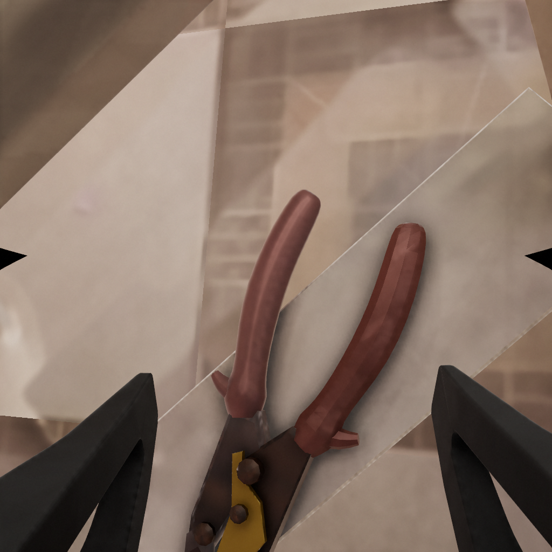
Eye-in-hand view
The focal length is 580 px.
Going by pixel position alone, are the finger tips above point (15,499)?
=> yes
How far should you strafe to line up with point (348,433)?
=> right 1 inch
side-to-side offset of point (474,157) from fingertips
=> right 3 inches
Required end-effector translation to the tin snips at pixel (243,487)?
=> left 1 inch; down 5 inches; forward 3 inches
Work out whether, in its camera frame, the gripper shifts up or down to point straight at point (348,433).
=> down
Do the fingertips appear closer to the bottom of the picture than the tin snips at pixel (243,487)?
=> no
